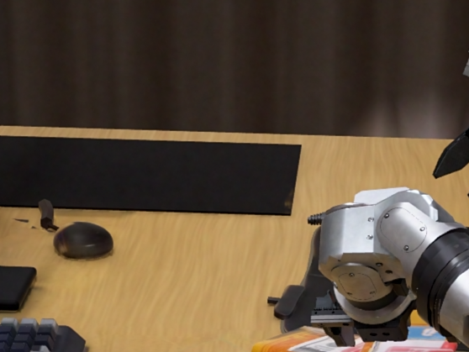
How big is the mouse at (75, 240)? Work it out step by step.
True span ≈ 6.7 cm
Endpoints: (53, 240), (113, 240)
Span in pixels = 113 - 53 = 60 px
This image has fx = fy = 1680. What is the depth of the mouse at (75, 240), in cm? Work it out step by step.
Distance from the camera = focal length × true span / span in pixels = 1680 × 6.7 / 60 = 187.6 cm
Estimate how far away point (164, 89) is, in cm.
264.9
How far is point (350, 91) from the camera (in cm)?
260.8
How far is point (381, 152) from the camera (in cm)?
223.2
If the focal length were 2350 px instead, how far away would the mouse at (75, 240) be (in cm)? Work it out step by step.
Distance from the camera = focal length × true span / span in pixels = 2350 × 6.7 / 60 = 262.4 cm
